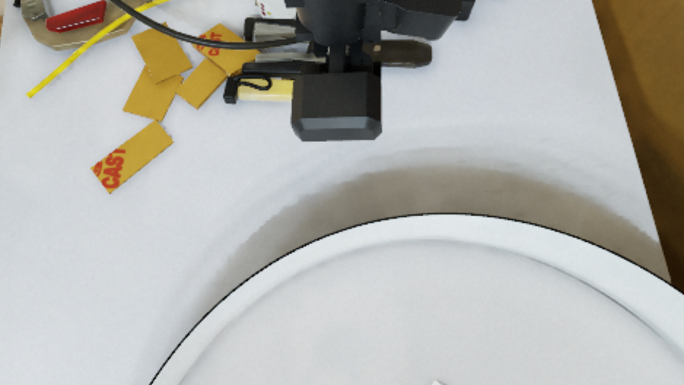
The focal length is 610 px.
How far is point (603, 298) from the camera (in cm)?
51.4
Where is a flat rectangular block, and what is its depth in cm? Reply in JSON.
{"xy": [140, 150], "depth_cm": 58.6}
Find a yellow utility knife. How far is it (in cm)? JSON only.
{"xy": [241, 88], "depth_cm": 59.4}
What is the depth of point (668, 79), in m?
0.581
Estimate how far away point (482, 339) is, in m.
0.507
